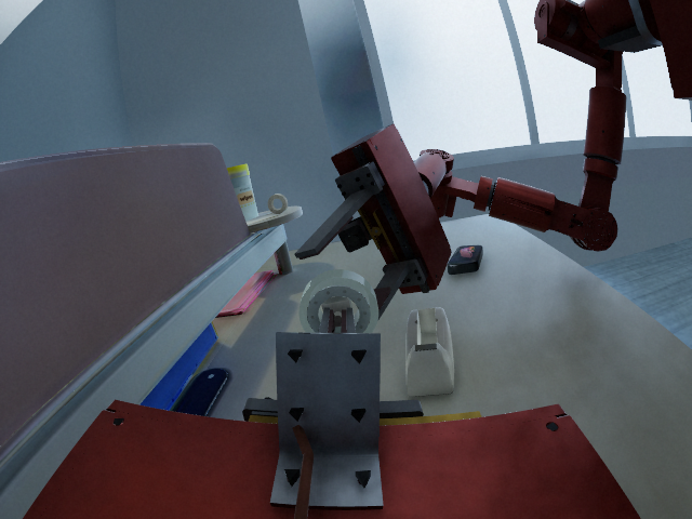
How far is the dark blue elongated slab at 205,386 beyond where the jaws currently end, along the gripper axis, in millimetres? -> 144 millimetres from the fingertips.
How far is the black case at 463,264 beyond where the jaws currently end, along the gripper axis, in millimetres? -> 358 millimetres from the fingertips.
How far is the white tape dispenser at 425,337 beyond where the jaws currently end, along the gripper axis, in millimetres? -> 164 millimetres from the fingertips.
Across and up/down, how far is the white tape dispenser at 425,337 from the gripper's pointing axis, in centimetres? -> Shift 10.2 centimetres right and 11.1 centimetres down.
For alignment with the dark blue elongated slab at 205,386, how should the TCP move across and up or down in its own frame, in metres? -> Move 0.182 metres left and 0.182 metres down.
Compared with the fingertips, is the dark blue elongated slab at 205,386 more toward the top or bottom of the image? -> The dark blue elongated slab at 205,386 is closer to the bottom edge than the fingertips.
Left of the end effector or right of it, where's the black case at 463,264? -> Right, no doubt.
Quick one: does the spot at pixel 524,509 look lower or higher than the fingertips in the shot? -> In the shot, the spot at pixel 524,509 appears lower than the fingertips.
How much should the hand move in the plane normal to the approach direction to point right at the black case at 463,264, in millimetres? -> The gripper should go 215 millimetres right and 80 millimetres down.
